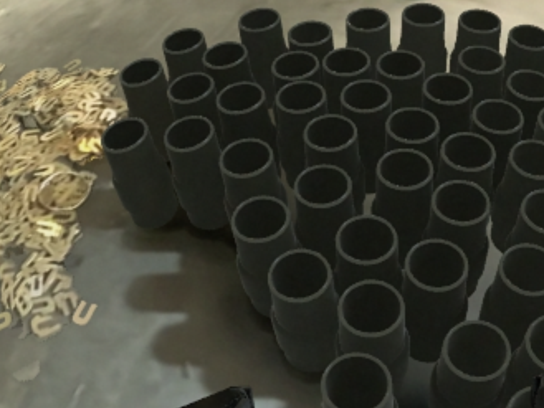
1. Is the spot at 276,309 more in the foreground than the spot at 4,101? (yes/no)
yes
2. How far away from the viewer does the spot at 528,123 sit in mm?
260
3. Depth reading at the spot at 491,321 in mm?
212
4. Which one's nearer, the spot at 276,248 or the spot at 472,337?
spot at 472,337
